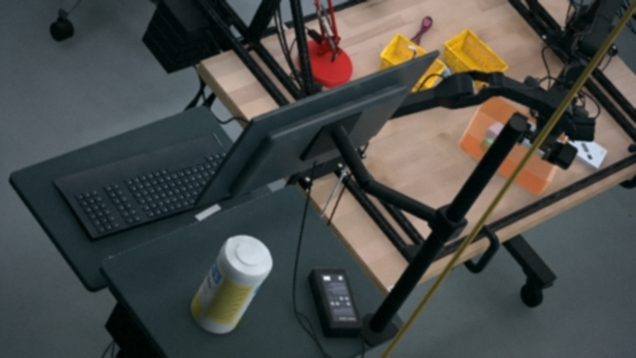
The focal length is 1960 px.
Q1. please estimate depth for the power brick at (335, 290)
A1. 4.29 m

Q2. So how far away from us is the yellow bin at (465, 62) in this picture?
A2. 5.21 m

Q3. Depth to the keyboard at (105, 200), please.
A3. 4.34 m

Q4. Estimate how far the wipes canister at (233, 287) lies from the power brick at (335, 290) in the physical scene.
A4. 0.34 m

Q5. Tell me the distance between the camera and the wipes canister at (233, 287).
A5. 4.03 m

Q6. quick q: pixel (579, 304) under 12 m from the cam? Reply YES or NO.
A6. YES

